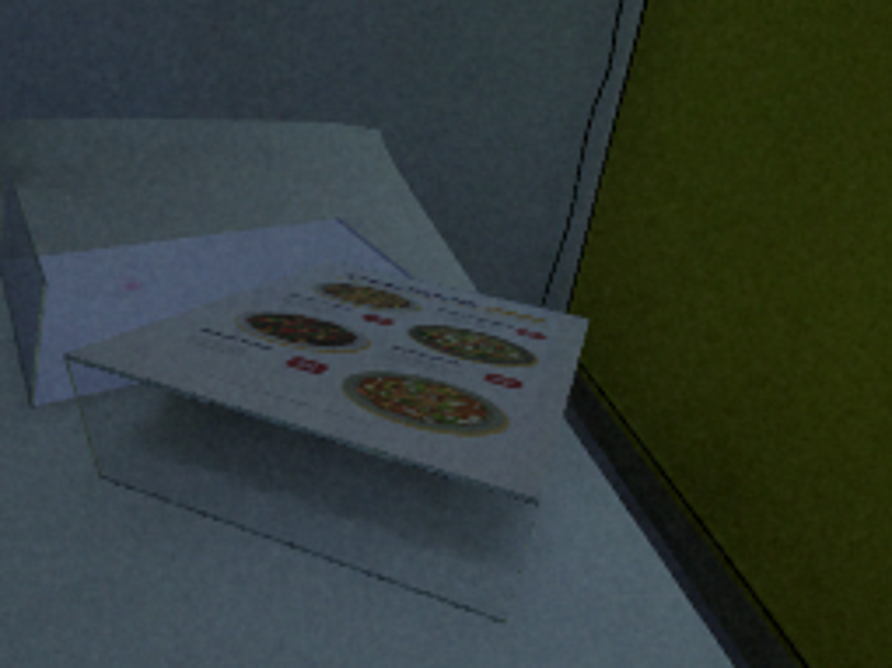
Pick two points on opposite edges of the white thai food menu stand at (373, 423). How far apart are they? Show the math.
Real size ≈ 20.7 cm
Endpoints: (88, 346), (548, 471)
Size in pixels = sqrt((548 - 88)^2 + (471 - 346)^2) = 477 px
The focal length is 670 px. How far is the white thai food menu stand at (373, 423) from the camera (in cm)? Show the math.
Depth = focal length * real size / size in pixels = 670 * 20.7 / 477 = 29.1 cm
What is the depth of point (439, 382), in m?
0.331
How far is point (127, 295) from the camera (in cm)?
49.8
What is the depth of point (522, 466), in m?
0.261
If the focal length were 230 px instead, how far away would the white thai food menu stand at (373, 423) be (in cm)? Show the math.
Depth = focal length * real size / size in pixels = 230 * 20.7 / 477 = 10.0 cm
